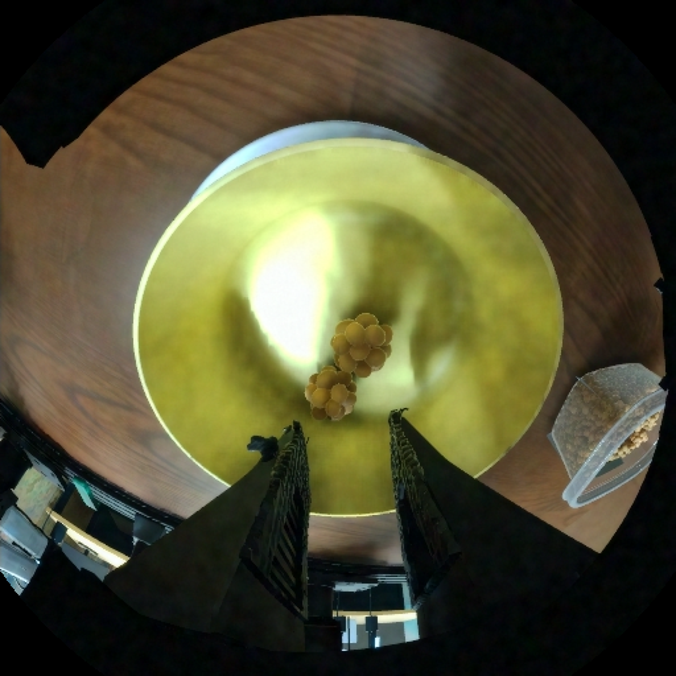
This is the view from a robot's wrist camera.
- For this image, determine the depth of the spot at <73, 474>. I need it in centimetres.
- ~24.0 cm
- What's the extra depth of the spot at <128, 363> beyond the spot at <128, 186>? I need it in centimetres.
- ~5.5 cm
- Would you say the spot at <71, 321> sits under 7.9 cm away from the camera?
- No
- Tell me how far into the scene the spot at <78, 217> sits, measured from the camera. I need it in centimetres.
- ~11.4 cm
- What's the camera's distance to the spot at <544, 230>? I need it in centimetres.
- ~12.3 cm
